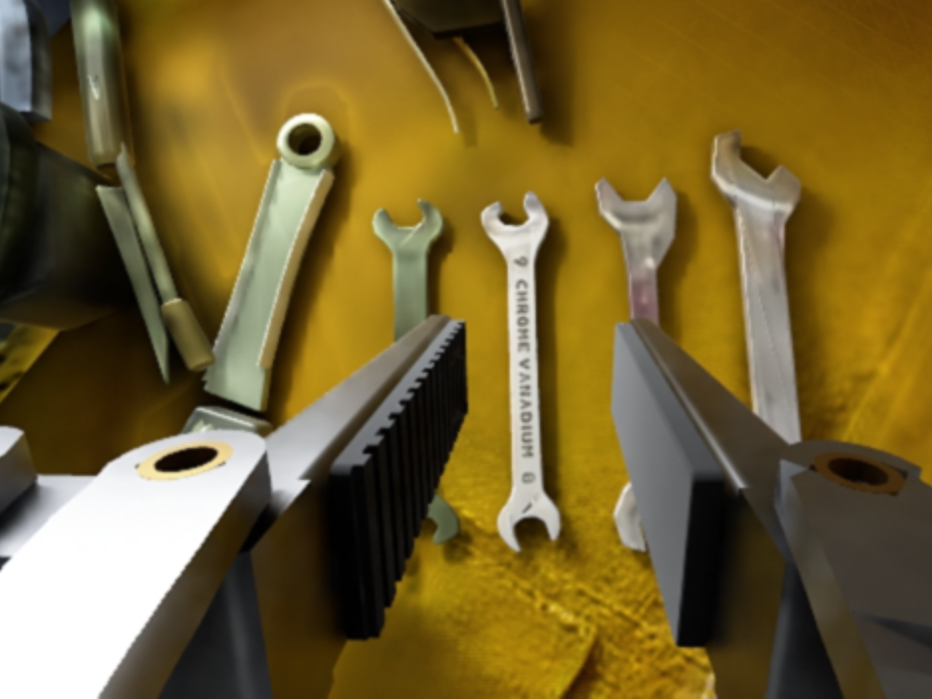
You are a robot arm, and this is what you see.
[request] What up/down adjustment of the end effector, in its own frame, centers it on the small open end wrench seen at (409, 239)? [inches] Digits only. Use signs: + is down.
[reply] -0.8
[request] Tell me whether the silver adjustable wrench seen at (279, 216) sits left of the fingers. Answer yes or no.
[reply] yes
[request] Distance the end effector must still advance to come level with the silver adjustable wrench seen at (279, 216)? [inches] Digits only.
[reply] 3.2
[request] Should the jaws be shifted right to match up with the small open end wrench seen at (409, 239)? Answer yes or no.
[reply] no
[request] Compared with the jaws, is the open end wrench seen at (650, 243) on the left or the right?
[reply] right
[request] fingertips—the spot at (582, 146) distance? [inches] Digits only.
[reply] 4.3
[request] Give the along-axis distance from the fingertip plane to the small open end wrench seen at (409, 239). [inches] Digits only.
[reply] 3.1
